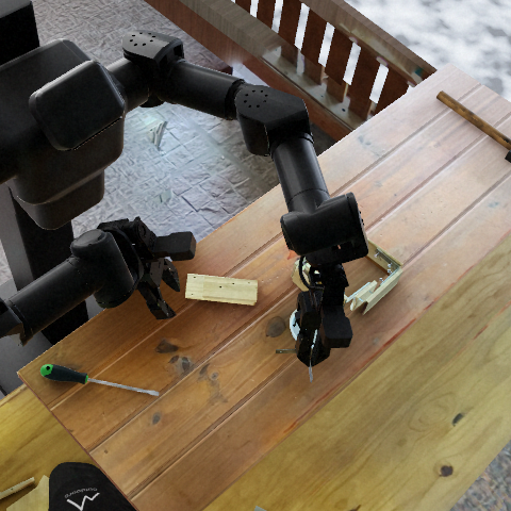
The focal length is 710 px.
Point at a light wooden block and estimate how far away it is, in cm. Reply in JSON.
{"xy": [217, 283], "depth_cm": 156.4}
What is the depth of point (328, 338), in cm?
116.7
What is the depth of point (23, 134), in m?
1.268
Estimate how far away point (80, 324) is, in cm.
234.2
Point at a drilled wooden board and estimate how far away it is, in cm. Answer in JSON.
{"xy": [196, 290], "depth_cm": 156.2}
